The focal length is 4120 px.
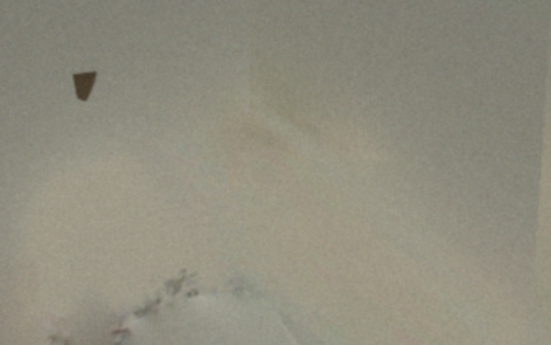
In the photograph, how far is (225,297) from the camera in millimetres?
4234

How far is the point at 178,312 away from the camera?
4.208 metres

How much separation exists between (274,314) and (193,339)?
0.098m

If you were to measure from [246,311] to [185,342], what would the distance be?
0.268ft

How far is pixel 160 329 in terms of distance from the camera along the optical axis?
419.6 cm

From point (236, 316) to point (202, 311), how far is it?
3.6 centimetres

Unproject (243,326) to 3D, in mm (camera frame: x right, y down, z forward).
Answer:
(-33, 157, 4207)

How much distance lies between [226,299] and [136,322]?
0.099 m

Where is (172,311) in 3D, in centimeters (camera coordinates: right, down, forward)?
(-10.5, 14.2, 421.0)

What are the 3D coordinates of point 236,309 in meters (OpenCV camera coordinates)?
(-0.040, 0.140, 4.224)

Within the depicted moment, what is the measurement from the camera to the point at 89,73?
4.043 metres

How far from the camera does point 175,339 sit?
4.185 m

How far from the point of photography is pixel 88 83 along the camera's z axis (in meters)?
4.041

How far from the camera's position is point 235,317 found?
4214 mm

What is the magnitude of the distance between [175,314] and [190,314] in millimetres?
15

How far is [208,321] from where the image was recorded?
4202mm

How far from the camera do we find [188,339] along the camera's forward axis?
13.726 ft
